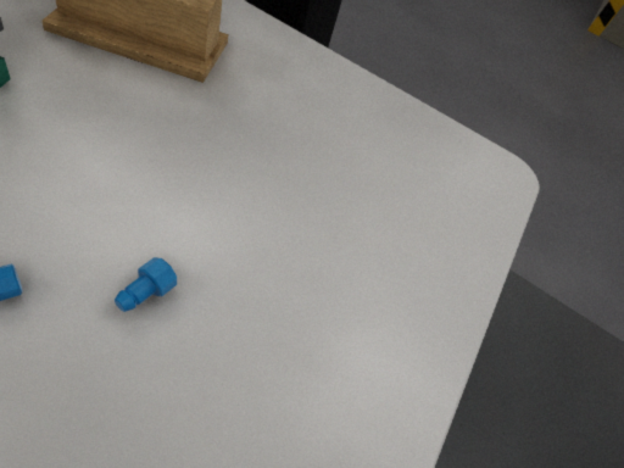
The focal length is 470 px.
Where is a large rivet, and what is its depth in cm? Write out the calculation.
Location: (162, 279)
Edge pixels: (117, 305), (171, 266)
Span in the image = sqrt((171 - 117)**2 + (305 - 266)**2) = 67 px
True span ~ 3.8 cm
Depth = focal length * true span / span in the image = 470 * 3.8 / 67 = 26.7 cm
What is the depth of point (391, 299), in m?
0.341
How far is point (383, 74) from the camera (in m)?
1.966
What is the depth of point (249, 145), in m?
0.401
